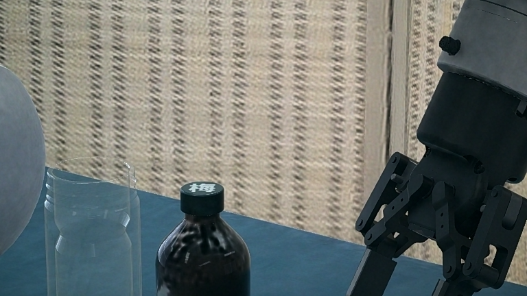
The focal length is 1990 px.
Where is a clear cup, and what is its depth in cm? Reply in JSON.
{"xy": [105, 266], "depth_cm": 138.7}
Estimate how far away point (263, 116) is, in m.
2.05
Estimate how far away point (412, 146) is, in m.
1.98
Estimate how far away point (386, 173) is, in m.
1.33
